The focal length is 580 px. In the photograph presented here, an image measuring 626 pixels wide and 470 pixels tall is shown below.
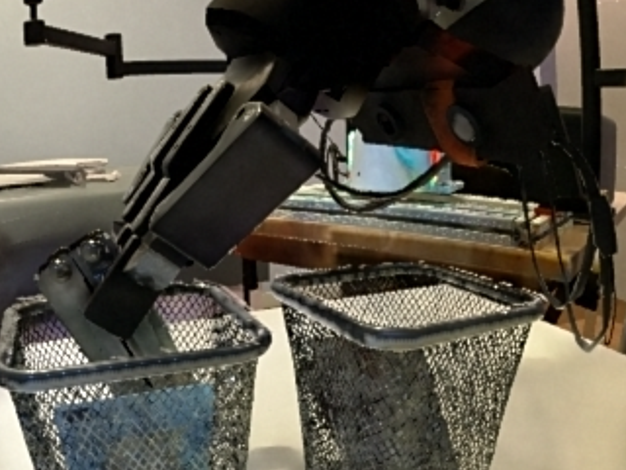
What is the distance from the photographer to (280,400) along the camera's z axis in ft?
1.266

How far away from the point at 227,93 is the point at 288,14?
37mm

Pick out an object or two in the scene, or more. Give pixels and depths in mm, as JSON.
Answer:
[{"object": "gray pen holder", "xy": [372, 335], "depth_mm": 195}]

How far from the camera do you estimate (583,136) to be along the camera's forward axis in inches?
37.65

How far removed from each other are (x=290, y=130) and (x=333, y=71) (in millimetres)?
46

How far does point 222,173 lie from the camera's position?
178 mm

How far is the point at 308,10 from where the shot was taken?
0.203 meters

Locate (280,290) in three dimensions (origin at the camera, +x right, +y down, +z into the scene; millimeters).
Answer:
(-14, 24, 251)

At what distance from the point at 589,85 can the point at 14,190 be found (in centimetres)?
183.9

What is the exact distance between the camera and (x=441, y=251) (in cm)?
79.4

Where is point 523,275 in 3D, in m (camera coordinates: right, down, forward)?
(0.278, 0.044, 0.727)

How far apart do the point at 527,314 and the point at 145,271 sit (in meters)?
0.151

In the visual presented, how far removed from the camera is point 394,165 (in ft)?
2.802

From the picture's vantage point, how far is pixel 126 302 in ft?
0.698

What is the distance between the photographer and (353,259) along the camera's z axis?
34.75 inches
